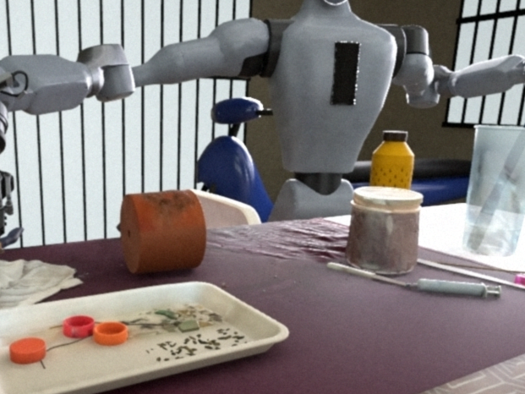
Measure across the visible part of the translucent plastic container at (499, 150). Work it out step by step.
Real size: about 22.0 cm
Opposite edges: (497, 256), (511, 126)
Size in pixels = sqrt((511 - 497)^2 + (256 - 126)^2) = 131 px
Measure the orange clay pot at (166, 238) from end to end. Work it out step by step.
Real size: about 11.3 cm
Opposite edges: (159, 191), (166, 270)
Size in pixels = sqrt((166 - 159)^2 + (270 - 191)^2) = 79 px
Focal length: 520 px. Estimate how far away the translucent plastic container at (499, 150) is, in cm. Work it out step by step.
Depth = focal length * real size / size in pixels = 520 * 22.0 / 131 = 87.3 cm
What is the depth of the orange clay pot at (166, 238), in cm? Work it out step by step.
Depth = focal length * real size / size in pixels = 520 * 11.3 / 79 = 74.4 cm
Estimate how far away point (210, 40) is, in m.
1.180
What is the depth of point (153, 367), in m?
0.435
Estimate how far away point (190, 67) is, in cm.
116.1
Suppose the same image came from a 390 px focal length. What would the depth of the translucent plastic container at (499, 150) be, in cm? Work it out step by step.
Depth = focal length * real size / size in pixels = 390 * 22.0 / 131 = 65.5 cm
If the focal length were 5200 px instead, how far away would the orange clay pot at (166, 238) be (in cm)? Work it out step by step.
Depth = focal length * real size / size in pixels = 5200 * 11.3 / 79 = 743.8 cm
